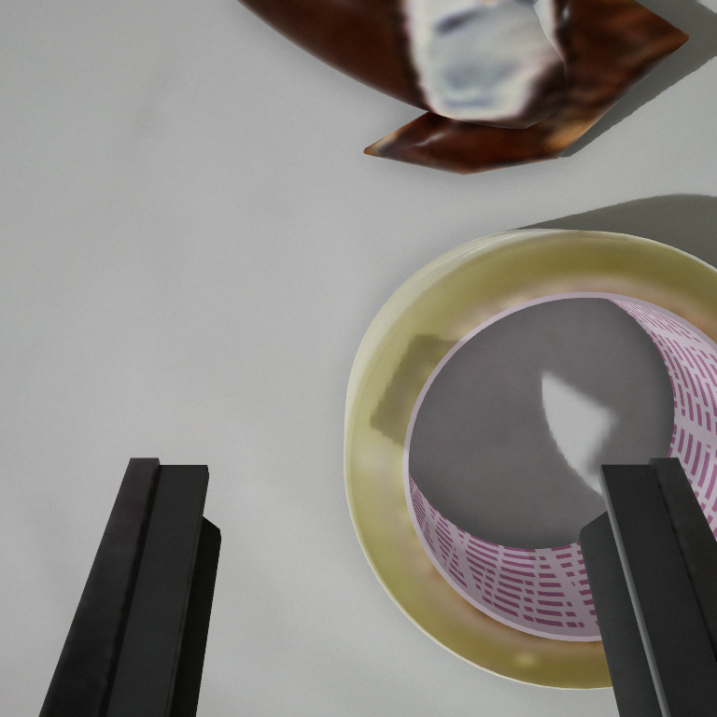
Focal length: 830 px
please estimate depth for the point at (94, 644)
Report lengths in centimetres. Just the number.
Answer: 10.3
How far is the point at (477, 155) from me, looking through this camera, in centimetres? Just the number.
Answer: 20.7
What is the true 3D distance from the point at (94, 644) to the point at (524, 565), in centimetres? Just the number.
Answer: 14.6
How far does the point at (408, 399) lie from the point of view of this shot, in centimetres? Just the number.
Answer: 18.1
